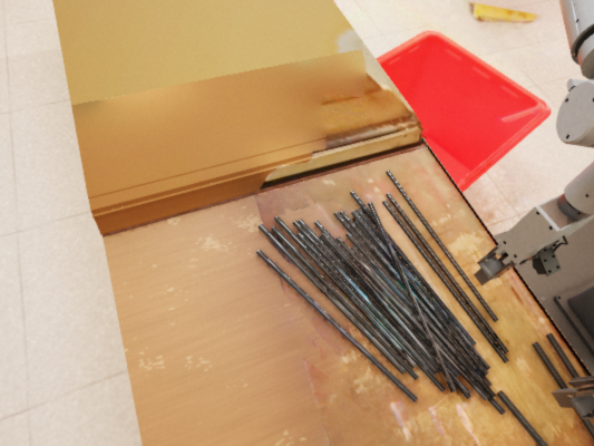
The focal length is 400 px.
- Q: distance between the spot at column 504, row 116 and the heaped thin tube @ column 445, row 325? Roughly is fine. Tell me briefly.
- ~1.12 m
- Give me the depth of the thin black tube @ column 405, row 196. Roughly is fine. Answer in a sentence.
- I'd estimate 0.82 m.
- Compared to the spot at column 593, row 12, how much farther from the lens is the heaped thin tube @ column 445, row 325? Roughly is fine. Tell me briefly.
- 0.26 m.
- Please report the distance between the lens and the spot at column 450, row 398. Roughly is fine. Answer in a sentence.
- I'd estimate 0.63 m.
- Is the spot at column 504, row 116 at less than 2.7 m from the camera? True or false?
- True.
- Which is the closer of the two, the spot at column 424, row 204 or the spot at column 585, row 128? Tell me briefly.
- The spot at column 585, row 128, I think.
